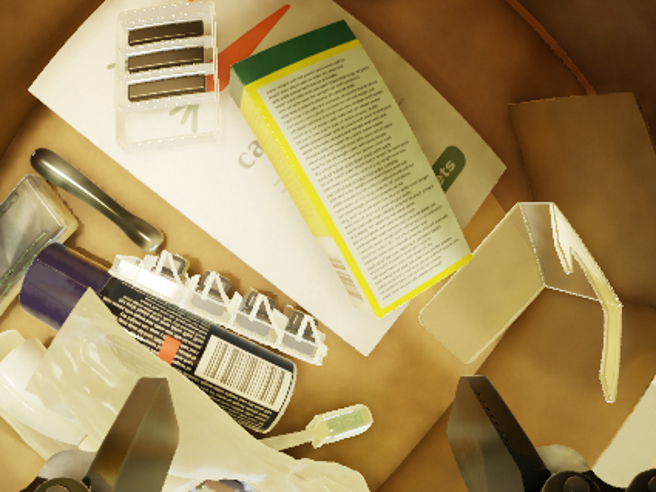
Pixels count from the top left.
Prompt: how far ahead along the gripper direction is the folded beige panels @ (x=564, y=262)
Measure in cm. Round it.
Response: About 4 centimeters.

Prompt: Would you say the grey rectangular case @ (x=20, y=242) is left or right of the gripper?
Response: Left.

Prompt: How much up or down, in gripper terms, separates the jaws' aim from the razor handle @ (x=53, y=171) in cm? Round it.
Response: Up by 6 centimeters.

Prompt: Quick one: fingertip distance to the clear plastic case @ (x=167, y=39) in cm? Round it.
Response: About 14 centimeters.

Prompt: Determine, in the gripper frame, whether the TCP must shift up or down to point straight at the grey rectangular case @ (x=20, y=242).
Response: Up.

